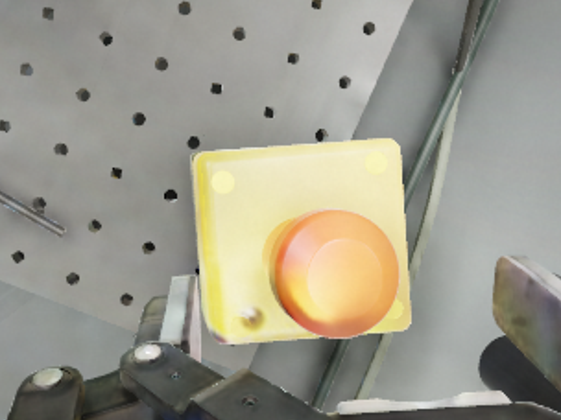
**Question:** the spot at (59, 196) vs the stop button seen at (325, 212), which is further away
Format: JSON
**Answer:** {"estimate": "spot at (59, 196)"}

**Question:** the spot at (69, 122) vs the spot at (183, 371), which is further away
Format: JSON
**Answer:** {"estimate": "spot at (69, 122)"}

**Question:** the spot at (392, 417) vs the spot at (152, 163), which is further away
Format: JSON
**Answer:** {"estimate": "spot at (152, 163)"}

